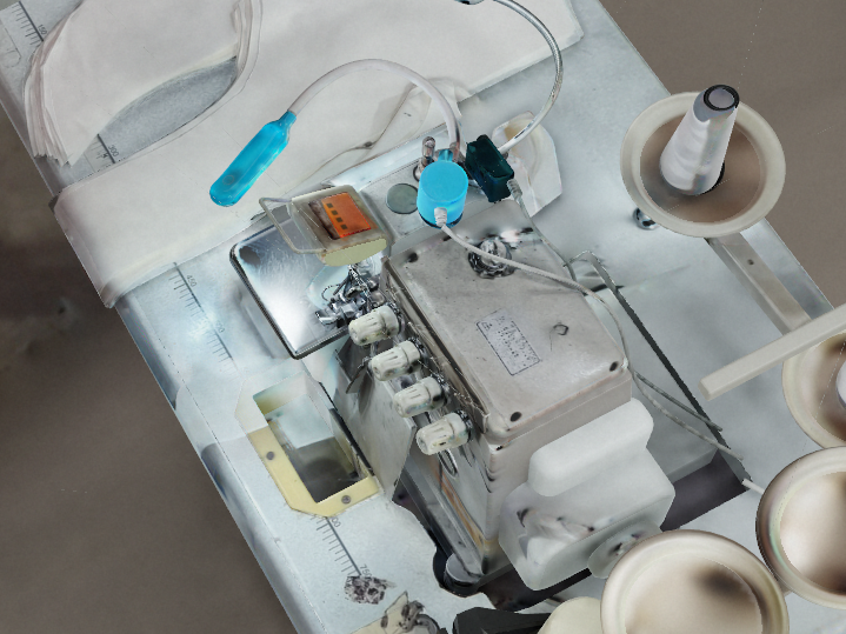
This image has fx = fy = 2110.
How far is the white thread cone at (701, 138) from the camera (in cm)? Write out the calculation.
Real span ≈ 4.4 cm
Edge pixels: (674, 132), (728, 144)
Apparent span = √((728 − 674)² + (144 − 132)²) = 55 px
Distance = focal length × real span ÷ apparent span = 2110 × 4.4 ÷ 55 = 168.8 cm
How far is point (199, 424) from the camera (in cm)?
175.2
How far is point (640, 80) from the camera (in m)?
1.920
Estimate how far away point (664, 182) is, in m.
1.681
